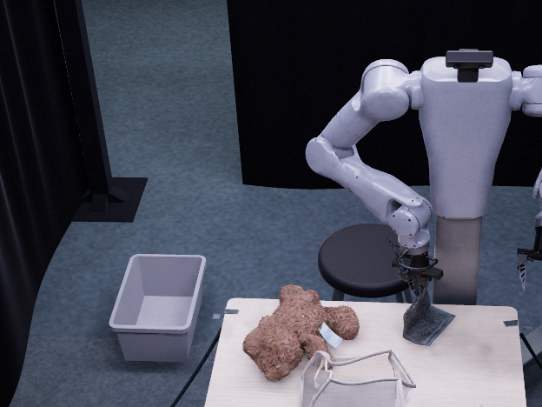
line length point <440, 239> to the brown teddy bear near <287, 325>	48 cm
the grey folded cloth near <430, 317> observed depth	291 cm
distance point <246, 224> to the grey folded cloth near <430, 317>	154 cm
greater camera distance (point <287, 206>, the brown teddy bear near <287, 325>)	Point <287, 206>
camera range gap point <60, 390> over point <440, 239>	75 cm
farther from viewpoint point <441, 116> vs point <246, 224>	Point <246, 224>
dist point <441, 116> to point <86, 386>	167 cm
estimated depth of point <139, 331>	361 cm
